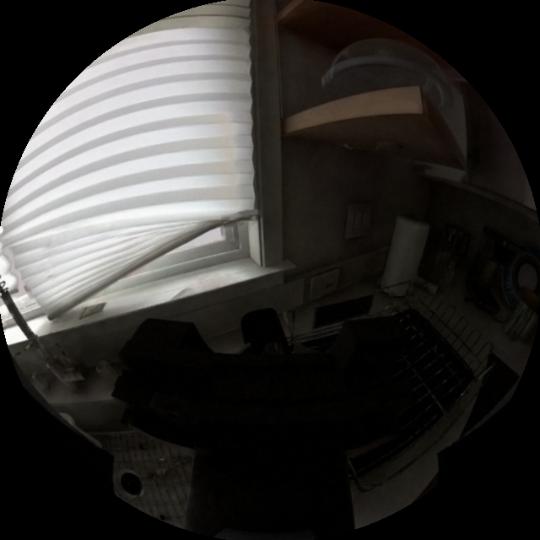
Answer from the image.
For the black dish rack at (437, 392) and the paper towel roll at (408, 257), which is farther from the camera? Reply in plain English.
The farther one is the paper towel roll.
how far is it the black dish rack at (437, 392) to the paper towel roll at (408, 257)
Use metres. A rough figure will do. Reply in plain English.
Estimated: 0.44 meters.
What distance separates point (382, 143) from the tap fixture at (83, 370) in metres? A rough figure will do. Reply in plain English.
Around 0.90 meters.
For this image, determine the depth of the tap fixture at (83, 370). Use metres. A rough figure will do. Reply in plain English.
0.26 meters.
